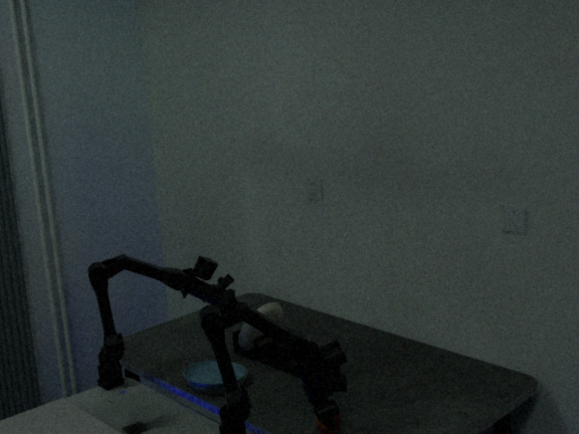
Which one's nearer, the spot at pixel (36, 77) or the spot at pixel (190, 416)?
The spot at pixel (190, 416).
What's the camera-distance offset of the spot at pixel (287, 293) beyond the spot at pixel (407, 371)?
69 centimeters.
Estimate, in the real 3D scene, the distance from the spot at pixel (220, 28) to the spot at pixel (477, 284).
149 centimeters.
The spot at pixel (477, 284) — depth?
245 centimeters.
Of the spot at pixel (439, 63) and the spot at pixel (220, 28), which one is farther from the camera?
The spot at pixel (220, 28).
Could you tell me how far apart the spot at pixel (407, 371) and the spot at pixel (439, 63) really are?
99 centimeters.
